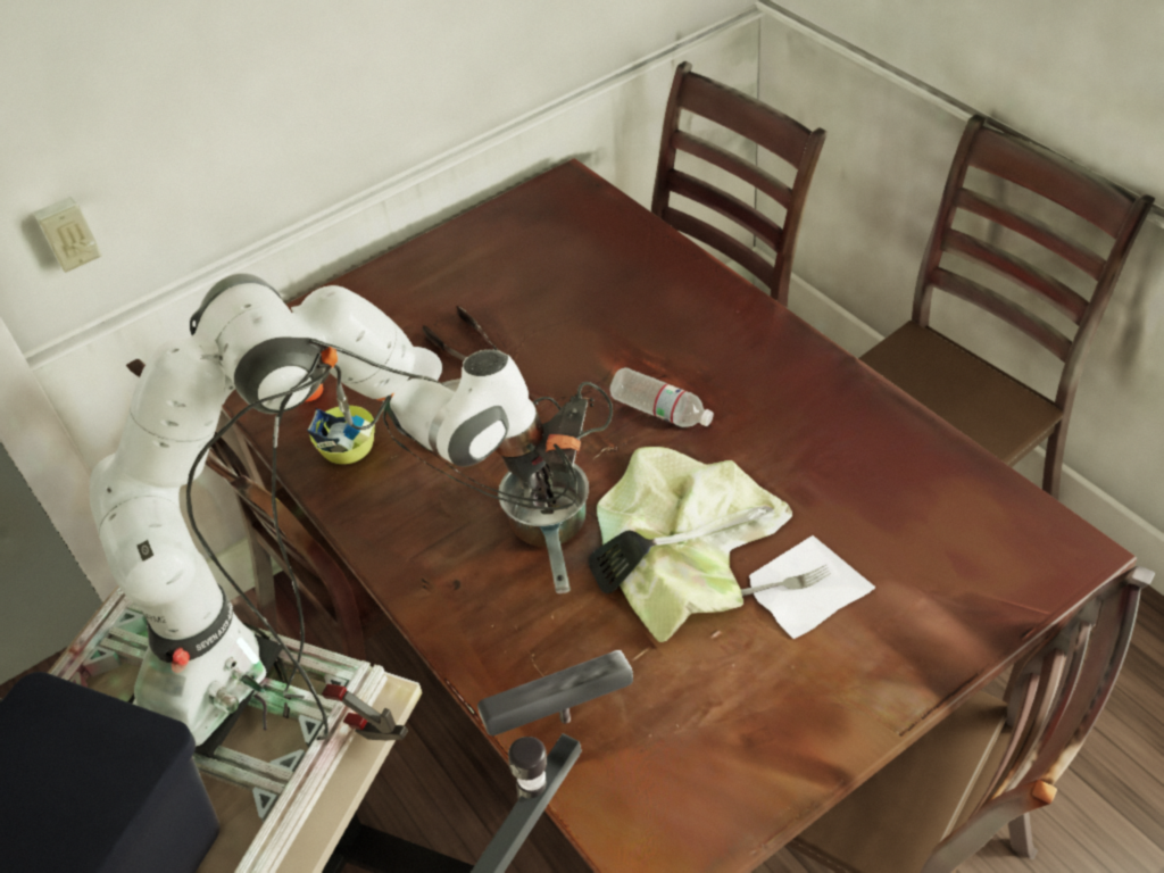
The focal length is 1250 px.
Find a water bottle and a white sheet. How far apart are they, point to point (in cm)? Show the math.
Water bottle: pixel (671, 399), depth ≈ 226.6 cm
White sheet: pixel (830, 596), depth ≈ 202.3 cm
Offset in the image plane ≈ 40.4 cm
Depth offset = 226.6 - 202.3 = 24.3 cm
Total distance = √(offset in the image plane² + depth offset²) = √(40.4² + 24.3²) = 47.1 cm
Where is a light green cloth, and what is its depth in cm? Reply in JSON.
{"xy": [721, 490], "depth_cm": 216.2}
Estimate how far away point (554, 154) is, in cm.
287.0
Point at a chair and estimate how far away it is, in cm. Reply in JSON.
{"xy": [989, 408], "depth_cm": 265.9}
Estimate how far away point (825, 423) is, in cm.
227.6
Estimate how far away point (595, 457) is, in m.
2.266
